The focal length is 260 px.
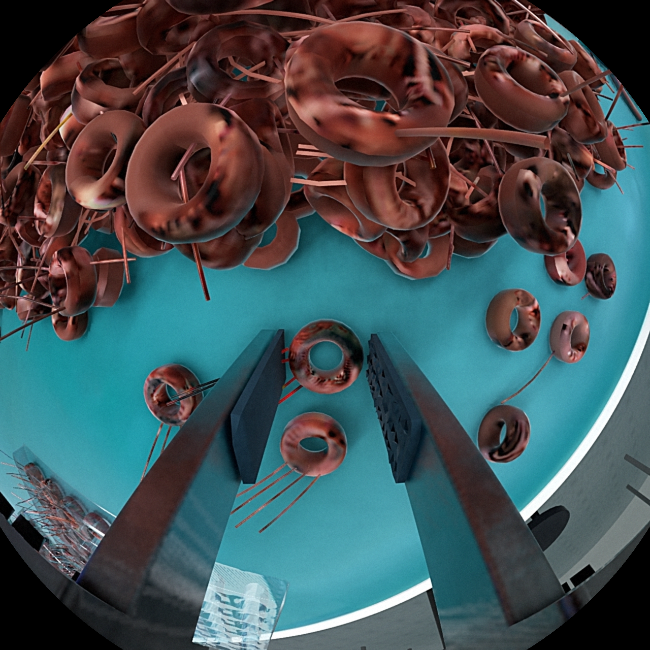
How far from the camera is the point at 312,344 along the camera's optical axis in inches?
3.48

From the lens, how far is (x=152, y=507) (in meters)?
0.023

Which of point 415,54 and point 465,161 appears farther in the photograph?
point 465,161

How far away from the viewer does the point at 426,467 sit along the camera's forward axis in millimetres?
39

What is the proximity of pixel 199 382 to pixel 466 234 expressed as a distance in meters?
0.114

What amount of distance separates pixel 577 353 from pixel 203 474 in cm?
15.5

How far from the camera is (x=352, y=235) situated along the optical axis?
76mm

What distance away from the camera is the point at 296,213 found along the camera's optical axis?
85 mm

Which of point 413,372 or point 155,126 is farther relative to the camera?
point 413,372

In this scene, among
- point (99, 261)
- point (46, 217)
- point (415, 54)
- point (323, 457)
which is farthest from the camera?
point (323, 457)

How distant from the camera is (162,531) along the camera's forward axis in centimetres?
2.0

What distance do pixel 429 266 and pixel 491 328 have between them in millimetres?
40

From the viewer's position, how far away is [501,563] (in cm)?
1.5

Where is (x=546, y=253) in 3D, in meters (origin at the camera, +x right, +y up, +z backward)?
(0.057, 0.018, -0.049)

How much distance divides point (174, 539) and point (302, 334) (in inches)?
2.81

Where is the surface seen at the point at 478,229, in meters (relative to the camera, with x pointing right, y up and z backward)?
(0.044, 0.027, -0.063)

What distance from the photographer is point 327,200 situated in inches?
2.81
